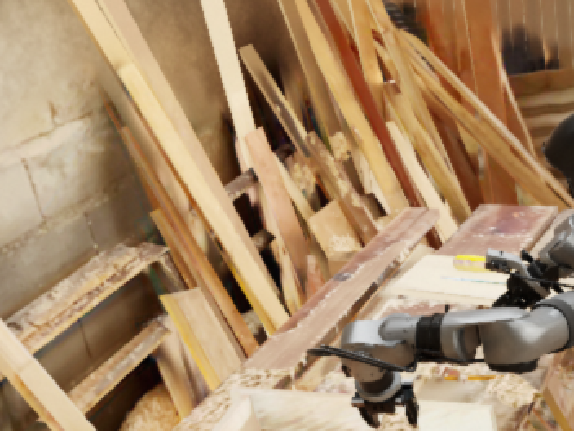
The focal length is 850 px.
Depth check: which is nearer the camera, the point at x=230, y=322 or the point at x=535, y=293? The point at x=535, y=293.
Depth check: which is nearer the camera, the point at x=387, y=342 or the point at x=181, y=116? The point at x=387, y=342.
What is the true 3D distance from the point at x=181, y=116 to the point at x=220, y=351? Report lengths in cm. No need to be exact. Say it as you would aloud. Sixty-nine centimetres.
Q: distance between the point at x=535, y=293 and the point at x=230, y=322? Report lengths in cm. No need to be exact. Say it as you would aloud. One hundred twenty-nine centimetres.
Work out how far the point at x=206, y=170 is from the camera's viewpoint. Report lengths in cm. No need to be exact. Say it as you would aloud. Two hundred forty-nine centimetres.
Give the depth of the point at x=220, y=351 relative to the camera. Report lengths in cm. No need to be exact. Say it as you would aloud. Two hundred forty-six centimetres.
How far do you reckon the point at x=387, y=342 is from the point at x=206, y=170? Report lengths in cm. No need to be exact. Say it as you would aloud. One hundred forty-eight centimetres.
